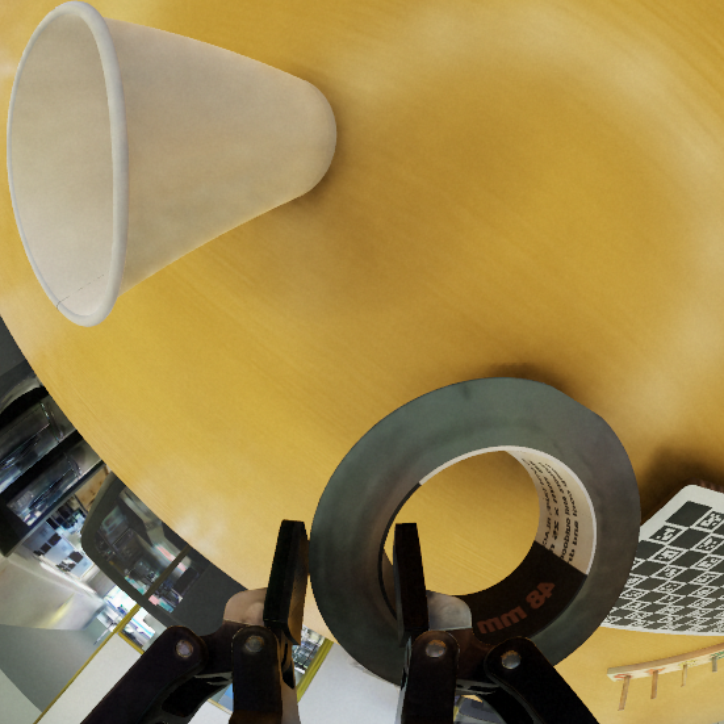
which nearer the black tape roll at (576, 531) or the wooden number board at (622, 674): the black tape roll
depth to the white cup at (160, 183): 60 millimetres
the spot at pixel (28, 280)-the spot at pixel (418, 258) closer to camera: the spot at pixel (418, 258)
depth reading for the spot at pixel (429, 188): 129 millimetres
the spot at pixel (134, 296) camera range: 252 millimetres
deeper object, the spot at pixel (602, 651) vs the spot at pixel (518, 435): the spot at pixel (602, 651)
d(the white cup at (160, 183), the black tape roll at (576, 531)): 168 millimetres
